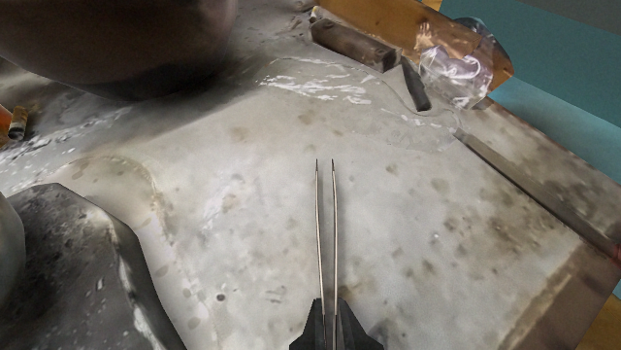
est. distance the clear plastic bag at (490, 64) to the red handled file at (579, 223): 142 mm
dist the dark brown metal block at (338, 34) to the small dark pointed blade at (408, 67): 82 mm
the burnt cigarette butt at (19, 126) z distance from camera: 201 mm
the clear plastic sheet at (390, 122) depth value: 204 mm
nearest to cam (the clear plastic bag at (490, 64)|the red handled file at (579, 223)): The red handled file
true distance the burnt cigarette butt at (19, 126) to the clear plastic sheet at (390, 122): 306 mm
